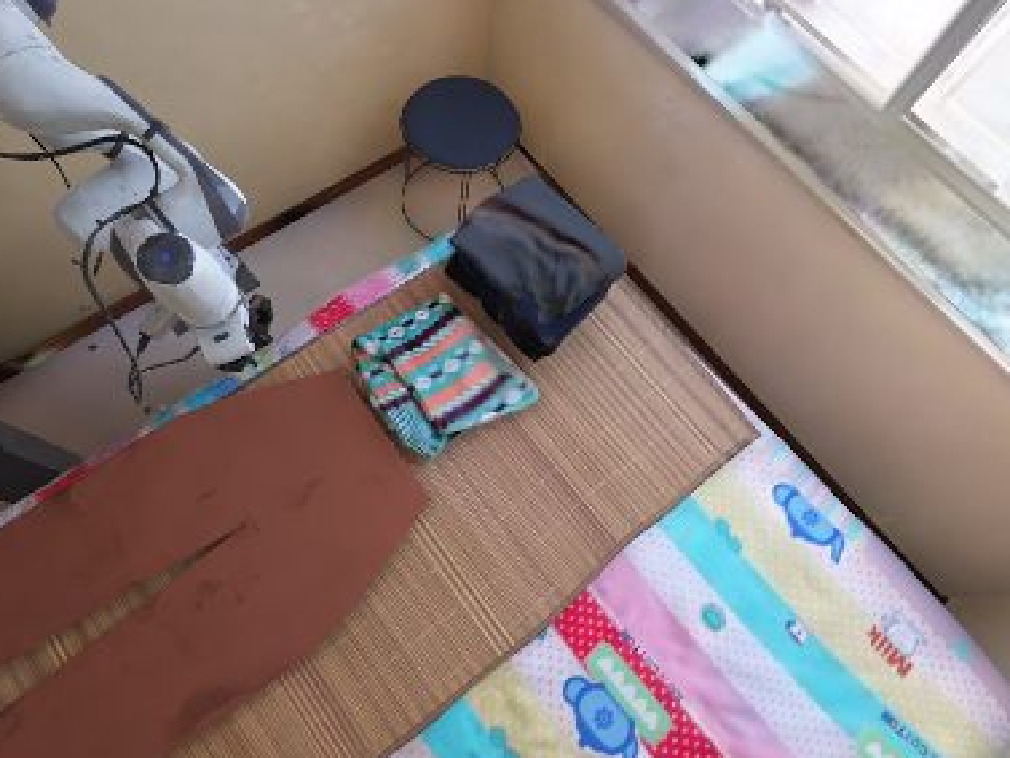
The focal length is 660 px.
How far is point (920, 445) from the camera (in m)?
1.606
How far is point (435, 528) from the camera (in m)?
1.306
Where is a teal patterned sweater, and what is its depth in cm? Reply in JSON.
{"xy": [446, 352], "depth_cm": 138.9}
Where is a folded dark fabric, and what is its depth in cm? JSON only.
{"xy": [531, 255], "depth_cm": 139.6}
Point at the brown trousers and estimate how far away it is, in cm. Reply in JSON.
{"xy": [245, 459], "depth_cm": 130.5}
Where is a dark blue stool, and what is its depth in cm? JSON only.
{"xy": [451, 132], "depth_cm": 186.4}
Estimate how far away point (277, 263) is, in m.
2.097
